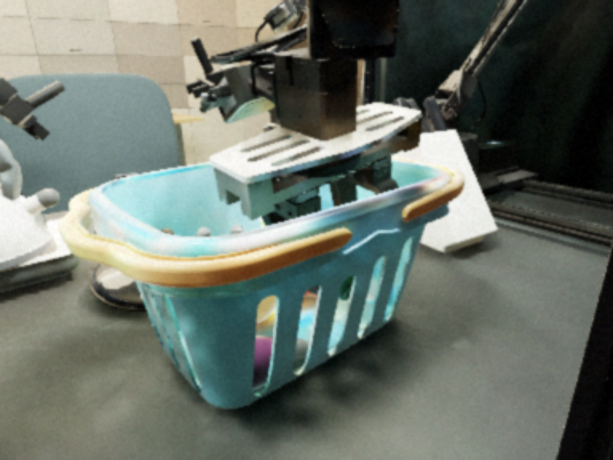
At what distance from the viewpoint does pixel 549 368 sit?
293 millimetres

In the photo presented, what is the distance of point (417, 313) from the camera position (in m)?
0.36

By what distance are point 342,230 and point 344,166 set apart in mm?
42

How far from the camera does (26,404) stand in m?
0.26

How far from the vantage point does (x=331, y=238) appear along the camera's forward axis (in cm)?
20.4

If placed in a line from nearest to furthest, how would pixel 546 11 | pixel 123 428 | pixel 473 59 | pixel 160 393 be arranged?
1. pixel 123 428
2. pixel 160 393
3. pixel 473 59
4. pixel 546 11

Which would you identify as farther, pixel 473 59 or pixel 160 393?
pixel 473 59

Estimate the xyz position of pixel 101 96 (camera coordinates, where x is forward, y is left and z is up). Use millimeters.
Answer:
(1087, 568, 369)

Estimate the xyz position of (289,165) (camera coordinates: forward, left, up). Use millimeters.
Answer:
(212, 9, 34)

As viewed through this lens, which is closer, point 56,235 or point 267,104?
point 267,104

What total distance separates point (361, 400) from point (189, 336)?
12.2cm

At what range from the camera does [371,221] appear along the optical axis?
0.744 ft

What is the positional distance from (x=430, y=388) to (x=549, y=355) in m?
0.10

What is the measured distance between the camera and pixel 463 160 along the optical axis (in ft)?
1.63

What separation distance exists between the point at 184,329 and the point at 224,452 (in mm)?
74

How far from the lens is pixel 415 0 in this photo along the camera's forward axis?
848 millimetres

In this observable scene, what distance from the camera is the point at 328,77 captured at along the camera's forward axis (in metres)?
0.22
